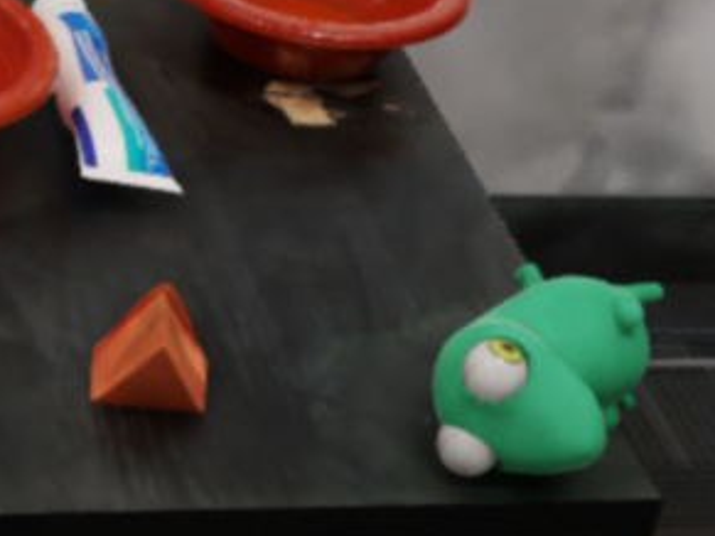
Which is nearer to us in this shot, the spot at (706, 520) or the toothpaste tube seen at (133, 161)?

the toothpaste tube seen at (133, 161)

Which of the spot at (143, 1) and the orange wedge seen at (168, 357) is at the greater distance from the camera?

the spot at (143, 1)

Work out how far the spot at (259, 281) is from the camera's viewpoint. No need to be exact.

approx. 1.4 m

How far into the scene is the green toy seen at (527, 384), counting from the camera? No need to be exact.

approx. 1.3 m

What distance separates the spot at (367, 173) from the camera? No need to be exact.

approx. 1.5 m

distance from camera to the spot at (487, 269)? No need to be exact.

approx. 1.4 m

